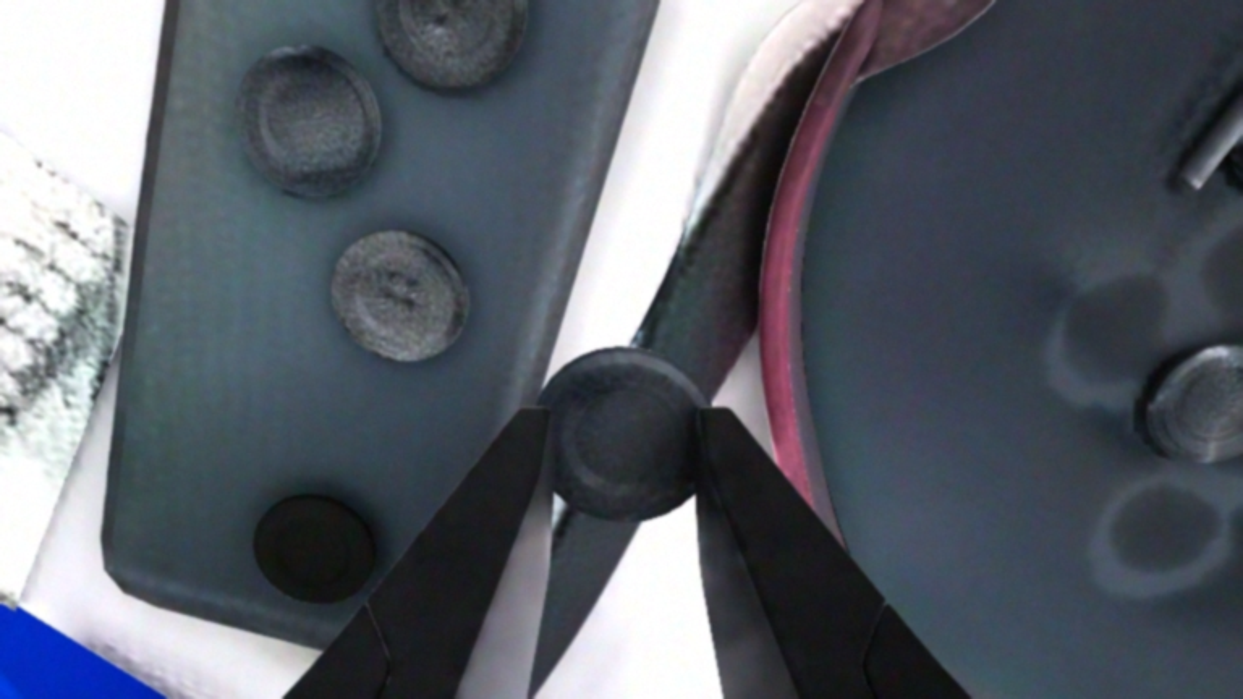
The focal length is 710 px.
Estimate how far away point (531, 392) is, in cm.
13.8
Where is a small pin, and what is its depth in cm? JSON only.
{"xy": [1229, 128], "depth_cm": 12.4}
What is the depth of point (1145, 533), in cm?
15.1
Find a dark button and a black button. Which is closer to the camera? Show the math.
Dark button: at (625, 440), depth ≈ 9.5 cm
Black button: at (313, 529), depth ≈ 14.3 cm
Comparison: 9.5 < 14.3
Closer: dark button
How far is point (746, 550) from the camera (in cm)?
6.6
